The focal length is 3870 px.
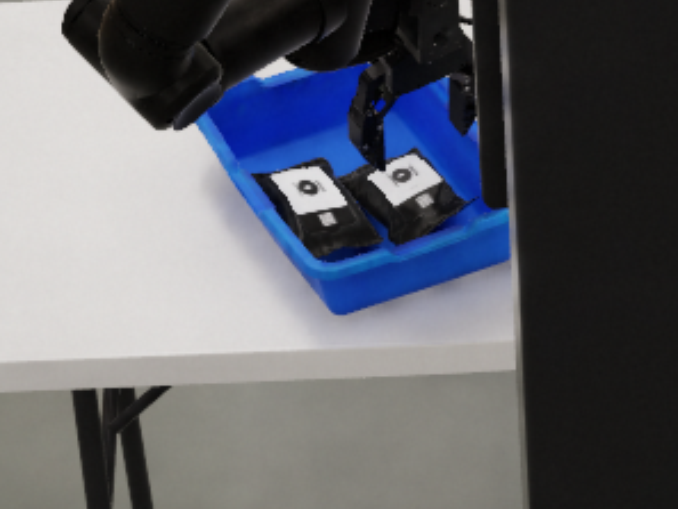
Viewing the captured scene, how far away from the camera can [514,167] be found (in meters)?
2.84

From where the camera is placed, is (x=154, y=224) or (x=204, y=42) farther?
(x=154, y=224)

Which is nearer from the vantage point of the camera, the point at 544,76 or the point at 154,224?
the point at 544,76

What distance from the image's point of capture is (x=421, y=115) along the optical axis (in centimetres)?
376.2

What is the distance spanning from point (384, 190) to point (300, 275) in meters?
0.12

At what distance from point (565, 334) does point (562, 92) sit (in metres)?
0.23

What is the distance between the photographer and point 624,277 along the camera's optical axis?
2895mm

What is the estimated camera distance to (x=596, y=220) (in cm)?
286.0

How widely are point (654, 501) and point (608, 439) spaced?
0.248ft

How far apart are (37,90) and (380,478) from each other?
861mm

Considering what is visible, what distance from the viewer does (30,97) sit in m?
3.88

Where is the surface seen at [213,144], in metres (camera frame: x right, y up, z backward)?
(-0.119, 0.104, -3.668)

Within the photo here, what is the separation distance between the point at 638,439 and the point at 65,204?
91.1 cm

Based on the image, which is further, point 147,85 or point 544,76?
point 147,85

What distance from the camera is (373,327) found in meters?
3.56

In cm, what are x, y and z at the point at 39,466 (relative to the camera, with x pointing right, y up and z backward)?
(-35.5, -25.2, -460.1)

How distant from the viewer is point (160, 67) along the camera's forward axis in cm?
310.3

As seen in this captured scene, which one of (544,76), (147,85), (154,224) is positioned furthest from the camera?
(154,224)

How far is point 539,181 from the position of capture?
2.84 m

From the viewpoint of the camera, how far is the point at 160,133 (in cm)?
381.6

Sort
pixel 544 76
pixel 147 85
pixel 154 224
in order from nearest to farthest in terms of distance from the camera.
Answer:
pixel 544 76 < pixel 147 85 < pixel 154 224

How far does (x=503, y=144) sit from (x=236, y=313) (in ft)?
2.09

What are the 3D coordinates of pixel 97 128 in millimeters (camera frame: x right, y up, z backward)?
(-239, 124, -3828)
